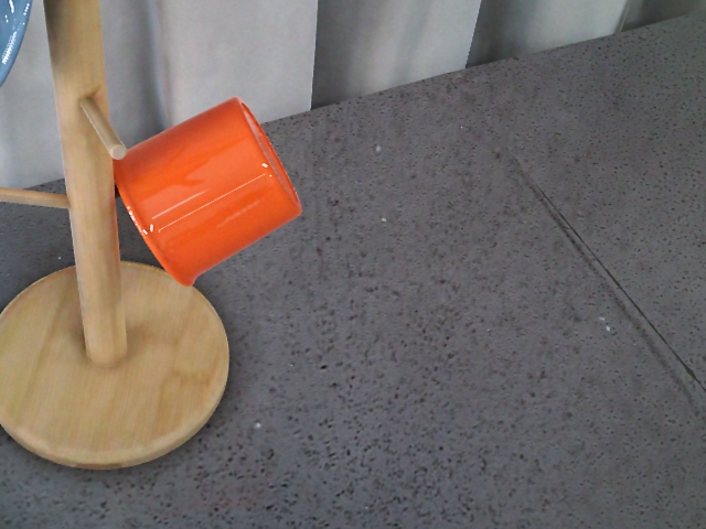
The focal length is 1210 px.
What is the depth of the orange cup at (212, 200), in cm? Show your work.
Actual size ≈ 6.5 cm
Endpoints: (170, 127), (240, 249)
Size in the image = √((240 - 170)² + (249 - 127)²) = 141 px
Depth = focal length · actual size / size in the image = 1210 · 6.5 / 141 = 55.8 cm
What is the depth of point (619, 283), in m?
0.733
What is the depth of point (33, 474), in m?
0.615
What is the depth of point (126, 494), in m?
0.613
